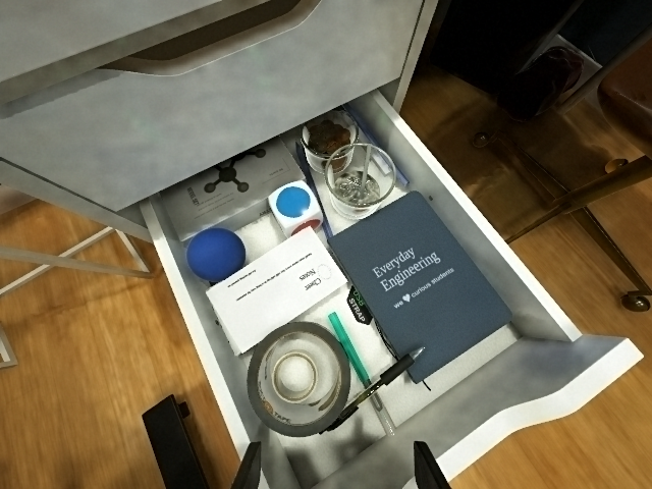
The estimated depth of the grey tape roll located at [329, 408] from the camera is 22 cm.
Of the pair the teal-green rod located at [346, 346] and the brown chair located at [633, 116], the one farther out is the brown chair.
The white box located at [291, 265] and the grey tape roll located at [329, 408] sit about 14 cm from each other.
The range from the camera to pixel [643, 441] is 66 cm.
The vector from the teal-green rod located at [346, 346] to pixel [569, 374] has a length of 19 cm.
